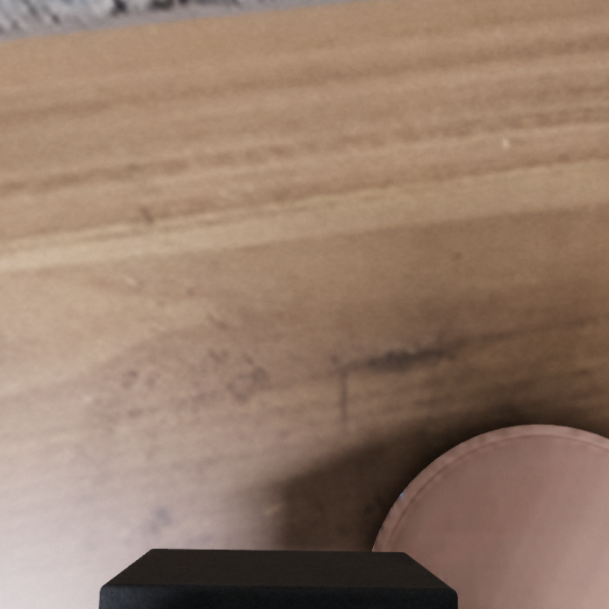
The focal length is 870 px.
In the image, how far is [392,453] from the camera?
229 millimetres

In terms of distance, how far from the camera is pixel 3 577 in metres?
0.215

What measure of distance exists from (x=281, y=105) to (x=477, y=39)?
6.3cm

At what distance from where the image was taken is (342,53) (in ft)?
0.829

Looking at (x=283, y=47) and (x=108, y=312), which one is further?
(x=283, y=47)

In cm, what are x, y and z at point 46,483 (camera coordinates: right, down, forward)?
(-6.5, 4.5, 22.1)

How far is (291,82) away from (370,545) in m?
0.130

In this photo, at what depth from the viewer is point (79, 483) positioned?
221 mm

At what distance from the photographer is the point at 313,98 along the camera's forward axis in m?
0.249

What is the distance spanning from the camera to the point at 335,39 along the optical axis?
0.253 meters

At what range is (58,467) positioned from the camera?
222mm

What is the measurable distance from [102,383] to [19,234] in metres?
0.047

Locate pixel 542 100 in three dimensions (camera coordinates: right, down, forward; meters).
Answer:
(0.070, -0.060, 0.254)

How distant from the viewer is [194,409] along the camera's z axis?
227 millimetres

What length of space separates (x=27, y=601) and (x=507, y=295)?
0.147 m

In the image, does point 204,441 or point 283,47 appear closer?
point 204,441

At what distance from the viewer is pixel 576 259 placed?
9.63 inches

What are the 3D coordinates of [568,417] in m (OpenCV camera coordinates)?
(0.071, 0.030, 0.235)

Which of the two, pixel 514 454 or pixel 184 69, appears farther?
pixel 184 69

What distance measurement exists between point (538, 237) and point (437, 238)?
2.9 cm

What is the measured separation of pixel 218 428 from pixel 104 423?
0.029 meters
